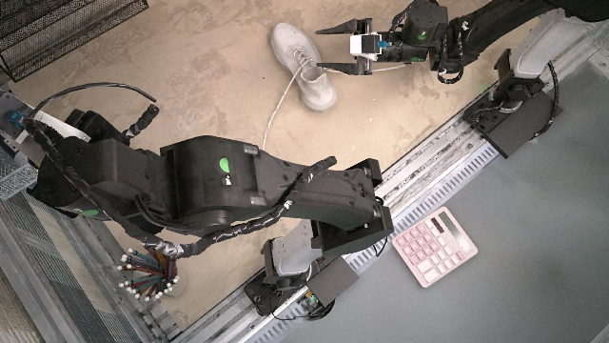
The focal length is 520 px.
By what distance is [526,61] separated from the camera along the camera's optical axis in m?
0.97

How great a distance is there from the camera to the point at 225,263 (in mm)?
1043

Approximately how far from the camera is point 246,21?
1.24 metres

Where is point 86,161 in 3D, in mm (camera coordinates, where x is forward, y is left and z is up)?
(406, 172, 8)

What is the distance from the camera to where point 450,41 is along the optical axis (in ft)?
3.09

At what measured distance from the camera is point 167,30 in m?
1.23

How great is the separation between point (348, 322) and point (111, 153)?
2.360 feet

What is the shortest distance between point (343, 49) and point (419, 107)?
22.6cm

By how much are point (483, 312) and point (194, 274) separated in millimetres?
581

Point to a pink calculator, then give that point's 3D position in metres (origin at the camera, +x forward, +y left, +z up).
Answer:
[423, 255], at (1.042, -0.242, -0.170)

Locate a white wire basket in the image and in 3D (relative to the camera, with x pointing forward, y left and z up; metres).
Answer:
[3,180], at (0.682, 0.398, -0.012)

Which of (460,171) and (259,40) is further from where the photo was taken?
(259,40)

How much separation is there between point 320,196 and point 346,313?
540 mm

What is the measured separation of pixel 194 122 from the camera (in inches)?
45.12

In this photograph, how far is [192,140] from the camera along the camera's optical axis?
1.525ft

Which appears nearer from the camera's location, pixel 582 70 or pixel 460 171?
pixel 460 171

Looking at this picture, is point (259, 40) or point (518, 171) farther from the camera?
point (259, 40)

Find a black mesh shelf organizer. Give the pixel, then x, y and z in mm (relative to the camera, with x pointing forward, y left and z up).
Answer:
(137, 12), at (1147, 372, 353)

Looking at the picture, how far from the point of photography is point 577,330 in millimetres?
1014

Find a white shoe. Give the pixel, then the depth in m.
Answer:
(294, 51), 1.154 m

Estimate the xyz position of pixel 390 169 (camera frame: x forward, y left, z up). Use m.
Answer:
(1.123, -0.188, 0.005)
